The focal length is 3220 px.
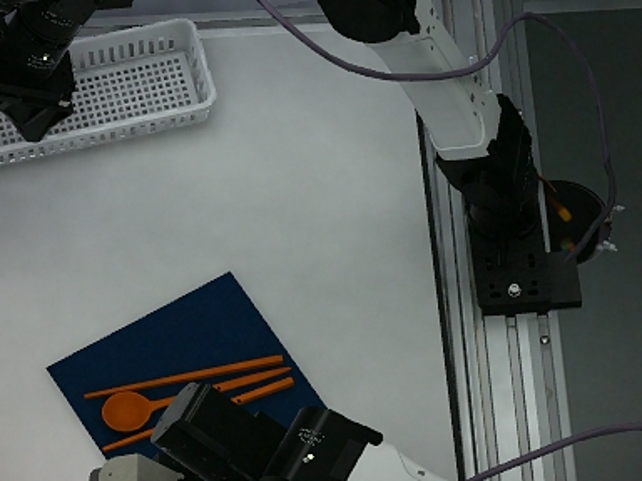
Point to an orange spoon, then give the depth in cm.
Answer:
(136, 413), 296.4 cm

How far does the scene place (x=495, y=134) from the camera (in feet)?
9.582

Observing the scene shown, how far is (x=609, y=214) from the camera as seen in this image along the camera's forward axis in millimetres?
3138

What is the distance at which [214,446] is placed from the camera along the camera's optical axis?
96.04 inches

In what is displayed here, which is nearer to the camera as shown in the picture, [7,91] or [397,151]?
[7,91]

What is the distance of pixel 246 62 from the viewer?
3179 mm

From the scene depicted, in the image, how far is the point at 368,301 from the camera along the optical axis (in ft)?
9.949

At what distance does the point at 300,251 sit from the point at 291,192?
67mm

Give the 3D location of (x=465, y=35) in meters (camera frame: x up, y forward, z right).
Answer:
(0.203, 3.194, 0.143)

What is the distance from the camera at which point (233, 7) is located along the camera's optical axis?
3.249 meters

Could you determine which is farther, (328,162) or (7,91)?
(328,162)

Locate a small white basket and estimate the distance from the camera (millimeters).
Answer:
(10, 156), 3113 millimeters

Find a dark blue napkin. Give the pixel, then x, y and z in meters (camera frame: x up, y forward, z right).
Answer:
(179, 341), at (-0.095, 3.006, -0.132)

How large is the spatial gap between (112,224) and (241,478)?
65.1 cm

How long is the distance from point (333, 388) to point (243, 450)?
21.69 inches

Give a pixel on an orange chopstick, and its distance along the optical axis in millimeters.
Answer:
[276, 386], 2972 millimeters

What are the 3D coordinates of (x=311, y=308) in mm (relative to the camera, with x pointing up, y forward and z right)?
(-64, 3029, -9)

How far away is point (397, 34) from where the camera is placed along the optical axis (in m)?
2.756

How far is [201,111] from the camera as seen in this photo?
310.1 cm

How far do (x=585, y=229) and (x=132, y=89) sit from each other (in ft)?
1.526
